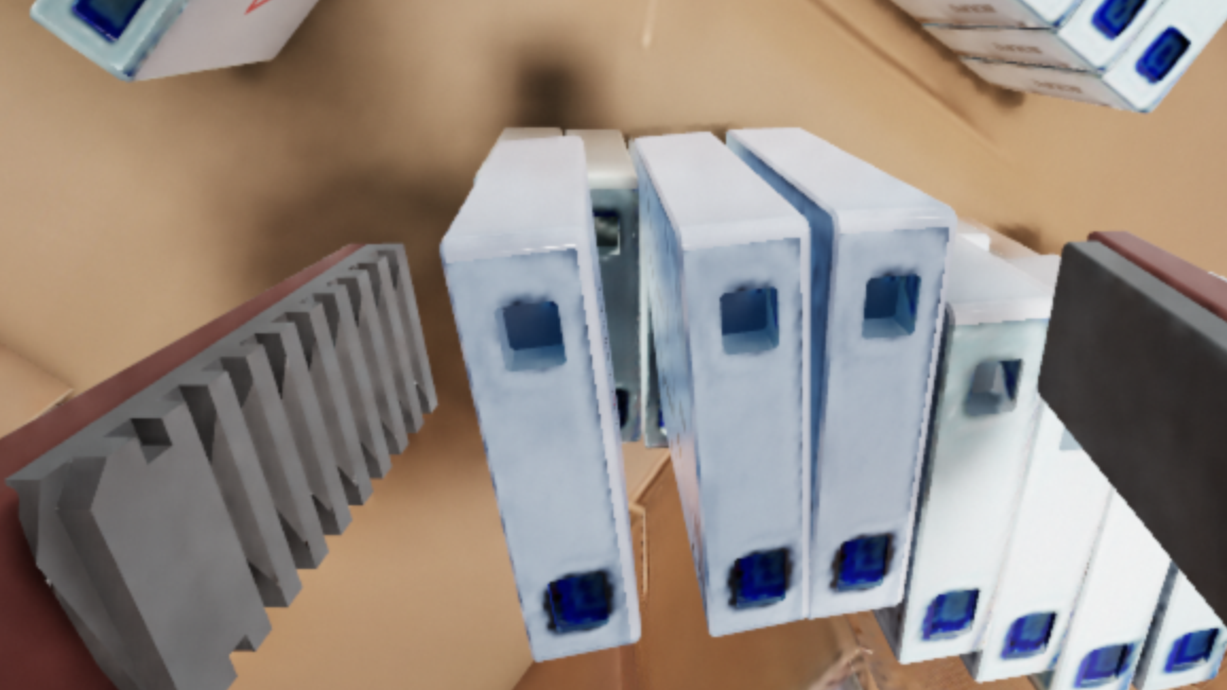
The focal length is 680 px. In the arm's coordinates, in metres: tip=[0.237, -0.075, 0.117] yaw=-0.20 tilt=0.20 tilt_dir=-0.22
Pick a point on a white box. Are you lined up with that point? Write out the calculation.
White box: at (559, 459)
Spot straight below the gripper: (689, 241)
Offset right in the picture ≈ -0.023 m
Offset up in the picture ≈ -0.035 m
Picture right, in the arm's axes = (cos(yaw), sin(yaw)) = (cos(-0.20), sin(-0.20)) = (0.980, -0.199)
Picture up, in the arm's axes = (-sin(yaw), cos(yaw)) = (0.199, 0.980)
Move = offset right × picture right + offset up × picture up = -0.023 × (0.980, -0.199) + (-0.035) × (0.199, 0.980) = (-0.030, -0.030) m
Goal = tip + move = (0.237, -0.075) + (-0.030, -0.030) = (0.207, -0.105) m
Length of the move = √((-0.030)² + (-0.030)²) = 0.042 m
Lined up (within 0.02 m)? 0.042 ≥ 0.02, so no
